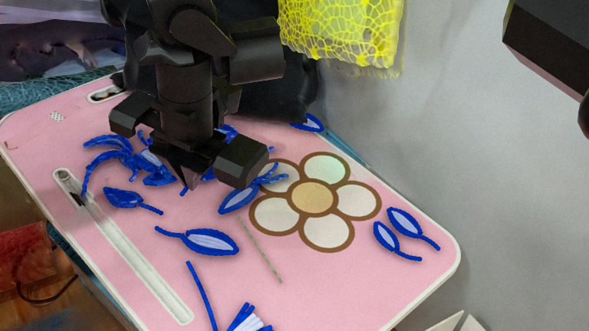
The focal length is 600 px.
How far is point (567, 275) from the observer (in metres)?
0.64

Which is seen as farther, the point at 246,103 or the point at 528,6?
the point at 246,103

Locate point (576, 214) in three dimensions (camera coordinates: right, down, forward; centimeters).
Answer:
(28.6, 4.9, 60.6)

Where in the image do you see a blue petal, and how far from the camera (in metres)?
(150, 168), 0.799 metres

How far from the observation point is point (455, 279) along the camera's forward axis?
813 millimetres

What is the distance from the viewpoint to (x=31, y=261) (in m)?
0.95

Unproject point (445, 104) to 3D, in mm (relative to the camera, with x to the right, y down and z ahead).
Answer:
(181, -73, 712)

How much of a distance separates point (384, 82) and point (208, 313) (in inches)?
14.77

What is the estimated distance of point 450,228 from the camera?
785 mm

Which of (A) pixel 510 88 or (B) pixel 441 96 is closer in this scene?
(A) pixel 510 88

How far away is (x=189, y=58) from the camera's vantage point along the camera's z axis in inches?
22.99

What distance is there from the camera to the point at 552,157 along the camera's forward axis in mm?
607

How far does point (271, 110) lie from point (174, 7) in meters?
0.36

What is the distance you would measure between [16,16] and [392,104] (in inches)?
22.23

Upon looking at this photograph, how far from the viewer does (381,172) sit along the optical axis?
87.7 centimetres

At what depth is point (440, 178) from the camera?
2.517 feet

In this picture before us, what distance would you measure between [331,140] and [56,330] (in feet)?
1.75

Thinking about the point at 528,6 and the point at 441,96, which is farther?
the point at 441,96
